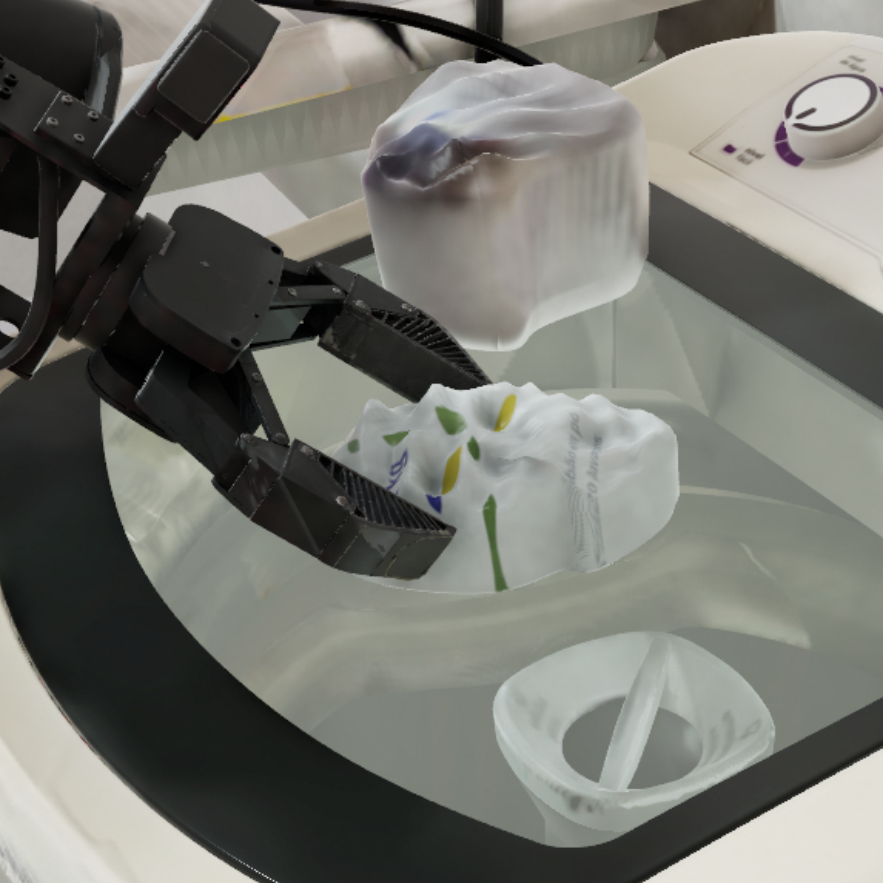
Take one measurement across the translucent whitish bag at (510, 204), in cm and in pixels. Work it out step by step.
True size ~ 13.0 cm
Endpoints: (365, 204), (648, 204)
Size in the image = 648 - 365 = 283 px
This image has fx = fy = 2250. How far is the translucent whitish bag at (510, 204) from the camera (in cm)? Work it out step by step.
Depth = focal length * true size / size in the image = 2250 * 13.0 / 283 = 103.4 cm
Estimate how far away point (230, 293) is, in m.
0.842
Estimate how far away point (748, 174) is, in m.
1.152
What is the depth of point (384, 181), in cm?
99.7
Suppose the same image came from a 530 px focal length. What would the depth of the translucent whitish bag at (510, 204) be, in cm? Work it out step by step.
Depth = focal length * true size / size in the image = 530 * 13.0 / 283 = 24.3 cm
